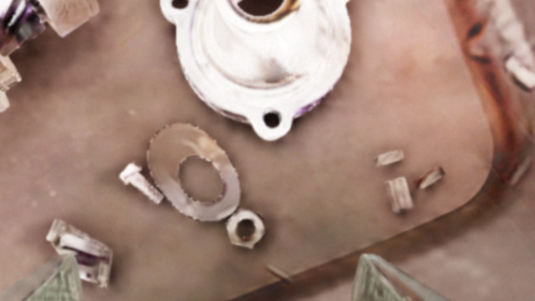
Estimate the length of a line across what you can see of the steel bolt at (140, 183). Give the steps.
Actual size ≈ 2.2 cm
Edges: (125, 168), (158, 202)
Size in pixels = √((158 - 125)² + (202 - 168)²) = 47 px
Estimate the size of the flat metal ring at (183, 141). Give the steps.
Actual size ≈ 5.2 cm
Edges: (155, 134), (234, 212)
Size in pixels = √((234 - 155)² + (212 - 134)²) = 111 px
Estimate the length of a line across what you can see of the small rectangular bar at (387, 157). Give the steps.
Actual size ≈ 1.3 cm
Edges: (376, 162), (402, 153)
Size in pixels = √((402 - 376)² + (162 - 153)²) = 28 px
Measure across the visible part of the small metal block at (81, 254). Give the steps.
Actual size ≈ 3.3 cm
Edges: (48, 235), (110, 271)
Size in pixels = √((110 - 48)² + (271 - 235)²) = 72 px
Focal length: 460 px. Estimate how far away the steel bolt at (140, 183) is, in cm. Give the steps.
Distance = focal length × actual size / size in pixels = 460 × 2.2 / 47 = 21.5 cm
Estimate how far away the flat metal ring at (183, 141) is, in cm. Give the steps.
Distance = focal length × actual size / size in pixels = 460 × 5.2 / 111 = 21.5 cm
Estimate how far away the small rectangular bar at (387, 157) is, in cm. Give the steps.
Distance = focal length × actual size / size in pixels = 460 × 1.3 / 28 = 21.4 cm
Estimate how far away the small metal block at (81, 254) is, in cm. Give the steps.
Distance = focal length × actual size / size in pixels = 460 × 3.3 / 72 = 21.1 cm
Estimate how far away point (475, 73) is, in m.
0.220
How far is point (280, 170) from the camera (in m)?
0.219
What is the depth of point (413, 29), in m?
0.221
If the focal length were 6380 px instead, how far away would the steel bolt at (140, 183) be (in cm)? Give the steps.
Distance = focal length × actual size / size in pixels = 6380 × 2.2 / 47 = 298.6 cm
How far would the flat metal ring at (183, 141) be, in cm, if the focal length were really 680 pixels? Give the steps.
Distance = focal length × actual size / size in pixels = 680 × 5.2 / 111 = 31.9 cm
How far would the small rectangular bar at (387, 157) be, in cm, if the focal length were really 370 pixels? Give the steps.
Distance = focal length × actual size / size in pixels = 370 × 1.3 / 28 = 17.2 cm
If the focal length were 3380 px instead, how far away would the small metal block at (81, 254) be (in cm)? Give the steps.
Distance = focal length × actual size / size in pixels = 3380 × 3.3 / 72 = 154.9 cm
